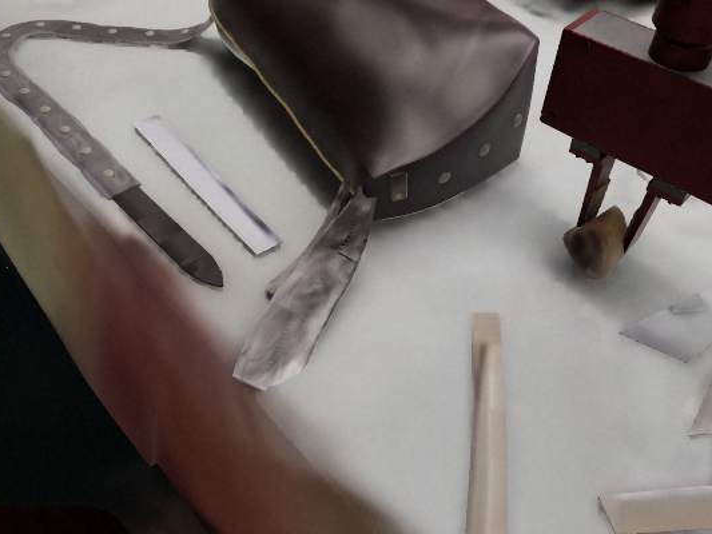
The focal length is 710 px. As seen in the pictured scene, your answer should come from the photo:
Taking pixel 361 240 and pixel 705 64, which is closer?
pixel 705 64

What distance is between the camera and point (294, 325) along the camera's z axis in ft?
1.61

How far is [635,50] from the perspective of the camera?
45.2cm

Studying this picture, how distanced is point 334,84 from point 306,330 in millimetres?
209

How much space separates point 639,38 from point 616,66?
27 millimetres

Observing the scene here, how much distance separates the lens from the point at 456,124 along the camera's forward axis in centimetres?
54.5

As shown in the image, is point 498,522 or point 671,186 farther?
point 671,186

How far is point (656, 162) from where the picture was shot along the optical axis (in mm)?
473

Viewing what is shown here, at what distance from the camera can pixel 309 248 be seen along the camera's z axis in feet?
1.75

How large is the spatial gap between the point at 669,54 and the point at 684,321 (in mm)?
196

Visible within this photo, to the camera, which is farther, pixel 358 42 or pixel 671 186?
pixel 358 42

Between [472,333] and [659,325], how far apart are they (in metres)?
0.14

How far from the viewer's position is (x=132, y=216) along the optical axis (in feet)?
1.88

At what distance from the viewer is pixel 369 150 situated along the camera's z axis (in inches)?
21.24

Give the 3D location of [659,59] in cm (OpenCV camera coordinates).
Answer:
(18.7, -12.8, 43.9)

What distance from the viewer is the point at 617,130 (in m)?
0.48

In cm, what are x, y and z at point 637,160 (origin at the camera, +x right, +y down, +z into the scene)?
(19.1, -7.2, 48.2)
